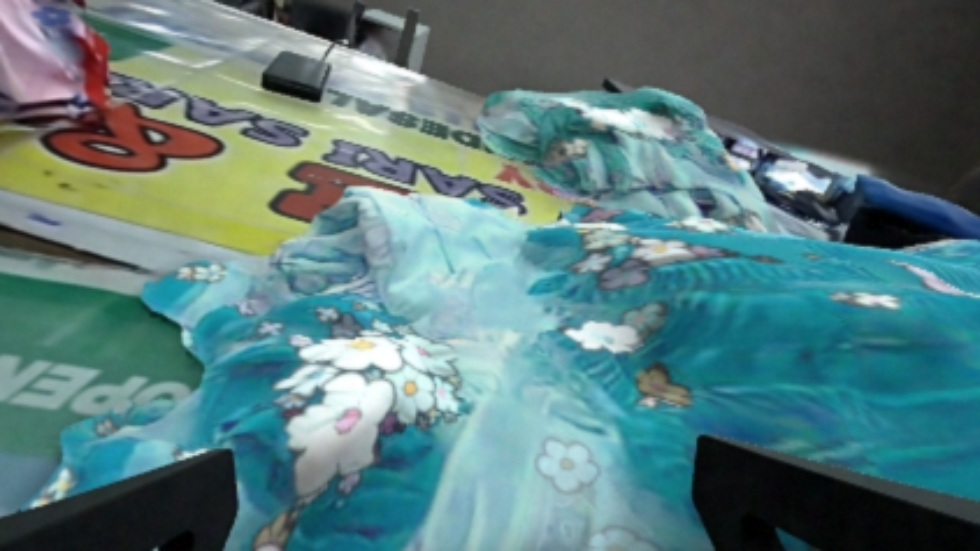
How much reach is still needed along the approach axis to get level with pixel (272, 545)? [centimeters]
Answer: 1.1 centimeters.
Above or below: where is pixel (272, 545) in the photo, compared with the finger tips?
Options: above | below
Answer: below
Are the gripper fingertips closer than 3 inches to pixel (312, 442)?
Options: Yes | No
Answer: Yes
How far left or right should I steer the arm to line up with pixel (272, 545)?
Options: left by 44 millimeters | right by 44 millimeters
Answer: left by 44 millimeters
